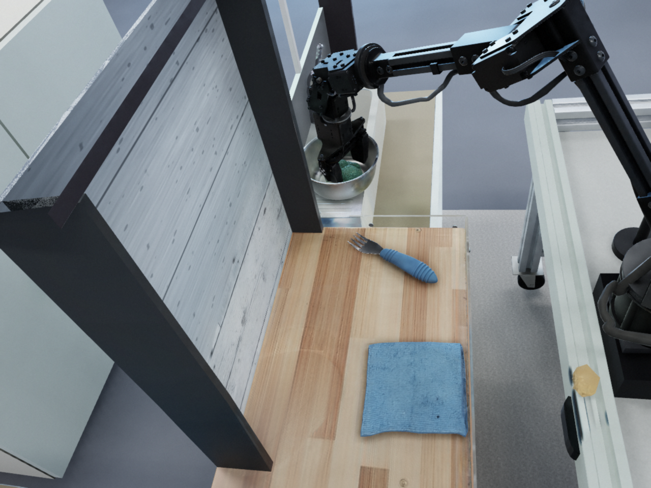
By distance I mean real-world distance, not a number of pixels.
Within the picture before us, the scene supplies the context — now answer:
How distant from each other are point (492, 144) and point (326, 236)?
40.33 inches

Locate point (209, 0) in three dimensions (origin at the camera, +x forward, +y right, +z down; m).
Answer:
(0.493, -0.111, -0.233)

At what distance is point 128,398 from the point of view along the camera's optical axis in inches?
48.49

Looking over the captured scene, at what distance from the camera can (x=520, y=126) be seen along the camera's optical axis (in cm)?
161.8

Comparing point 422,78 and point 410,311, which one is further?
point 422,78

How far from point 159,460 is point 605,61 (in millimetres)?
1105

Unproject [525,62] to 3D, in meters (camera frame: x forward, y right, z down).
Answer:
(0.403, 0.156, -0.142)

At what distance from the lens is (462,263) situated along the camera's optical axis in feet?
2.22

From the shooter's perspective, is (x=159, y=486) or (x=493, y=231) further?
(x=493, y=231)

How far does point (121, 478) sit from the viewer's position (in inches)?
43.66

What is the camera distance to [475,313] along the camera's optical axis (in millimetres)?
1219

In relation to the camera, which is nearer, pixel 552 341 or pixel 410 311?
pixel 410 311

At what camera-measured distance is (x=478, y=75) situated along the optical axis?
0.44 meters

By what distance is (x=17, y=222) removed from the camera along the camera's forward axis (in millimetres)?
268

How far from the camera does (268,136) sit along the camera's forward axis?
2.068 ft

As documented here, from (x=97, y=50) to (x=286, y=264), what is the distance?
2.627ft

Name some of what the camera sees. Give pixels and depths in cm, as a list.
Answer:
- fork (408, 263): 67.2 cm
- blue cloth (410, 394): 56.7 cm

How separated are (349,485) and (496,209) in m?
1.05
